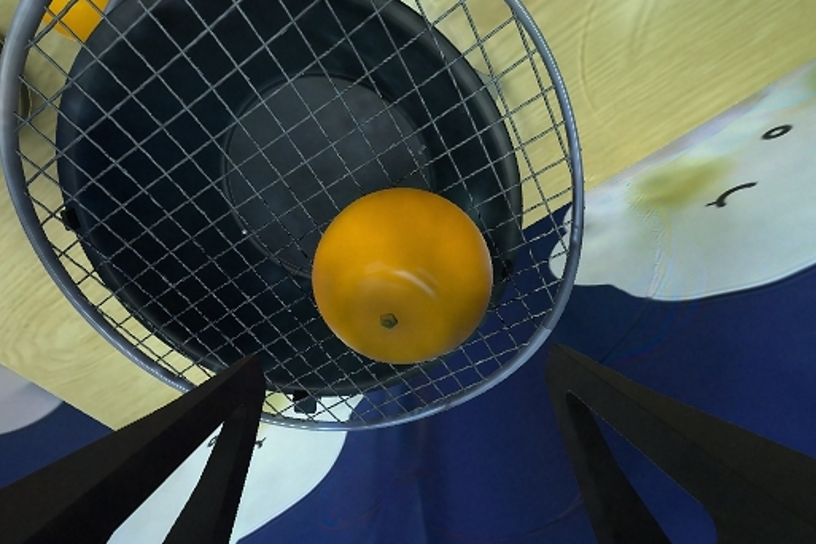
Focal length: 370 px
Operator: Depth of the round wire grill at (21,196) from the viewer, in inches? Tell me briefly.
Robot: The depth of the round wire grill at (21,196) is 6.5in.
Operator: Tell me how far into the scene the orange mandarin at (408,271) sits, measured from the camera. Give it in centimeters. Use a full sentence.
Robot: The camera sees the orange mandarin at (408,271) at a depth of 12.4cm.
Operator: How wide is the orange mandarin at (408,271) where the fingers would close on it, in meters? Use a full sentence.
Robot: The span of the orange mandarin at (408,271) from edge to edge is 0.069m.
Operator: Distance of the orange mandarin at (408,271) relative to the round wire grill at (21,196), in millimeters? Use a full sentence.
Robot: The real-world distance between the round wire grill at (21,196) and the orange mandarin at (408,271) is approximately 181mm.
